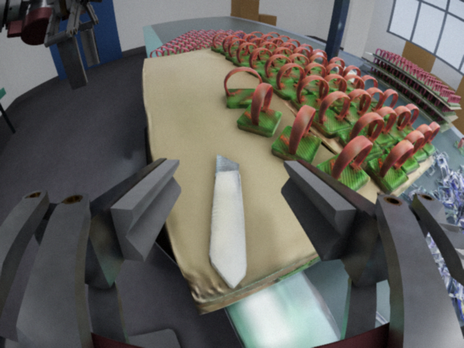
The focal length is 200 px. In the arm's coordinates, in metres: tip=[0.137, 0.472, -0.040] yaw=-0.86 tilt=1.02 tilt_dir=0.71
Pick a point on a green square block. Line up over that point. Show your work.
Green square block: at (388, 172)
Where the gripper would land: (230, 207)
Gap right in the image ≈ 0.166 m
Gap up in the image ≈ 0.034 m
Image right, in the arm's axes = (cos(yaw), sin(yaw)) = (cos(-0.86), sin(-0.86)) = (0.652, -0.758)
Image up, in the arm's axes = (-sin(yaw), cos(yaw)) = (0.758, 0.652)
Move = gap right × image right + gap up × image up = 0.166 × (0.652, -0.758) + 0.034 × (0.758, 0.652) = (0.134, -0.104) m
Goal = tip + move = (0.137, 0.472) + (0.134, -0.104) = (0.271, 0.368) m
Length of the move = √(0.134² + (-0.104)²) = 0.170 m
Already lined up (within 0.02 m)? 0.170 ≥ 0.02, so no
